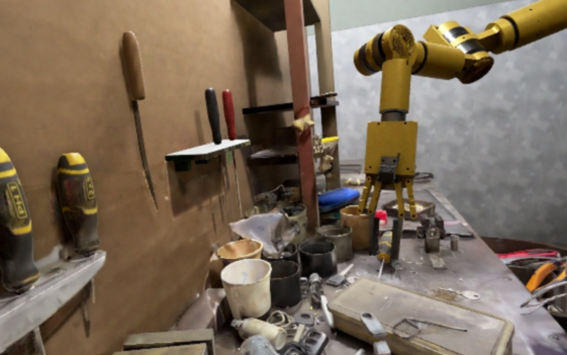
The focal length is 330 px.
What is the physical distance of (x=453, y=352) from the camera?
0.339 metres

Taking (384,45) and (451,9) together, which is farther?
(451,9)

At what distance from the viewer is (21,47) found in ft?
0.882

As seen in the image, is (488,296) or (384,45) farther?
(384,45)

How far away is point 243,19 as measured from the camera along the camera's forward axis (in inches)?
31.75

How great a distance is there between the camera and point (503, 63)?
63.96 inches

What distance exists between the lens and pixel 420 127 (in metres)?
1.768

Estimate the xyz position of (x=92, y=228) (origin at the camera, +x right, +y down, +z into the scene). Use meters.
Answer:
(-0.183, 0.048, 0.304)

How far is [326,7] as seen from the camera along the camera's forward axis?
3.320 ft

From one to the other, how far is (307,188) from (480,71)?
1.535ft

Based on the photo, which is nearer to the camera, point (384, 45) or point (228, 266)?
point (228, 266)

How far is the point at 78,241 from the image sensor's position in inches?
11.80

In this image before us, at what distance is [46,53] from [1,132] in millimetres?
89

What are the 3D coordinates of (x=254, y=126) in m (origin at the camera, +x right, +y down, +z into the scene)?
(-0.078, -0.132, 0.850)

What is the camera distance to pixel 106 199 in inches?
13.86

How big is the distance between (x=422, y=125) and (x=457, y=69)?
1133mm

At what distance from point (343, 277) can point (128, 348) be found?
347mm
